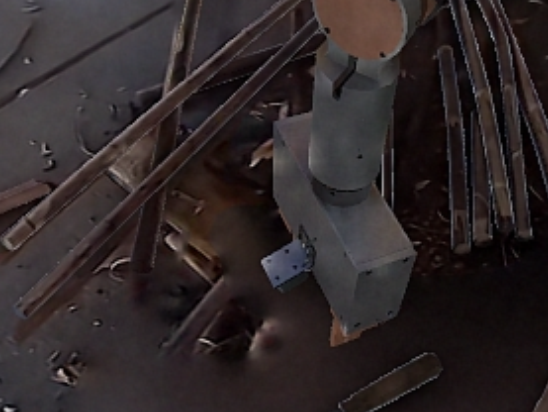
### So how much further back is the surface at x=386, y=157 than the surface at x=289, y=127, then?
I'd say 41.8 cm.

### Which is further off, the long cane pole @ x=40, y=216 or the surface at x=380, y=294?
I think the long cane pole @ x=40, y=216.

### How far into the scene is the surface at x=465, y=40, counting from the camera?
106.3 cm.

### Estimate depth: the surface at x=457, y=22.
Its depth is about 109.7 cm.

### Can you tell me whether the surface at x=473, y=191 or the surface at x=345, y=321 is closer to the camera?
The surface at x=345, y=321, by the look of it.

